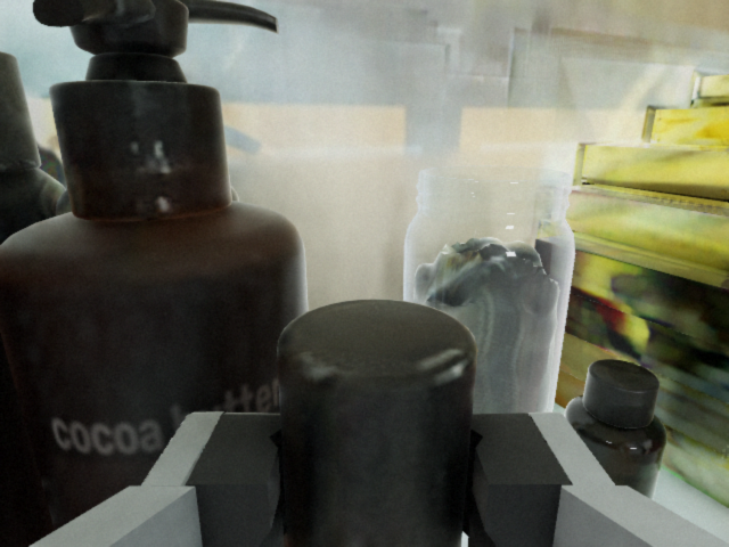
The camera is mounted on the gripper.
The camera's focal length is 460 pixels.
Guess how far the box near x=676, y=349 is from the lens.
The distance from the camera to the box near x=676, y=349 comes out to 251 millimetres.

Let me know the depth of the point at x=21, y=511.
The point at x=21, y=511 appears at a camera distance of 96 millimetres.

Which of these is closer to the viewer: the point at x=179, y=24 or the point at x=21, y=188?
Comparing how far the point at x=179, y=24 and the point at x=21, y=188 are from the camera, the nearer is the point at x=179, y=24.

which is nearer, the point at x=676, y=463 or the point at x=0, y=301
Out of the point at x=676, y=463 and the point at x=0, y=301, closest to the camera is the point at x=0, y=301.

